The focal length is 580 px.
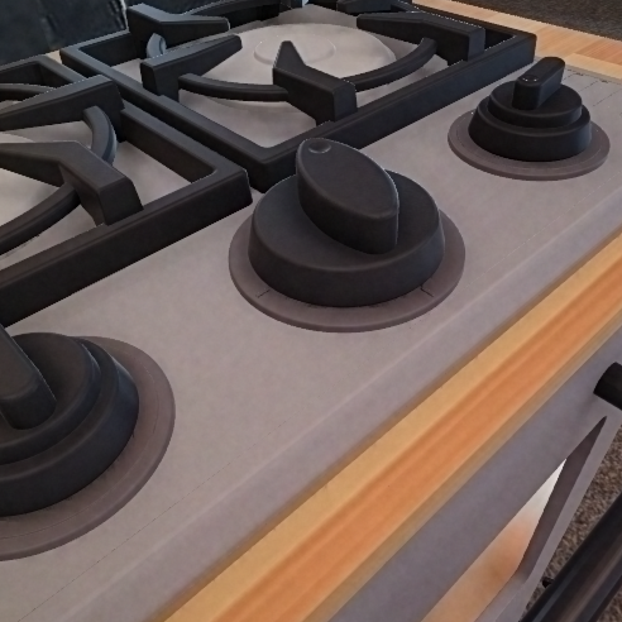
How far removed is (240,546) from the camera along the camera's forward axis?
0.328 feet

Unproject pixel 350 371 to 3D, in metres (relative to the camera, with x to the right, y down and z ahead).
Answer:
(0.008, 0.012, 0.117)

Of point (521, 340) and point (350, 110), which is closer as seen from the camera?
point (521, 340)

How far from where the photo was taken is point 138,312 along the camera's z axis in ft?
0.438

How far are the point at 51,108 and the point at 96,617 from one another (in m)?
0.146

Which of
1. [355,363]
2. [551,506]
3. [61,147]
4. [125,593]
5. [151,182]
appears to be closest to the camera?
[125,593]

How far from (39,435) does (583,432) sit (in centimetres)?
20.9

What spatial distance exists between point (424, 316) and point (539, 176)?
6.7 centimetres

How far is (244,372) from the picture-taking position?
0.388ft

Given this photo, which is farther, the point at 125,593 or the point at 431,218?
the point at 431,218

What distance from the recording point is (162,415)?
0.358 feet

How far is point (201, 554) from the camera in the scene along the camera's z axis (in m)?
0.095

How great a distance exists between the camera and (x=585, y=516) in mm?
651

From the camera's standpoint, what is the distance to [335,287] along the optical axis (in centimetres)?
12.5

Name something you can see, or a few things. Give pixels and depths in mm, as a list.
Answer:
- knob [317,243]: 129 mm

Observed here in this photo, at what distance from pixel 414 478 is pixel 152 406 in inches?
2.04

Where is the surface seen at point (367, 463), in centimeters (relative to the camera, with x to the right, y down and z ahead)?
(1.1, 3.0, 11.4)

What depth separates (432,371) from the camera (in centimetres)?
12.2
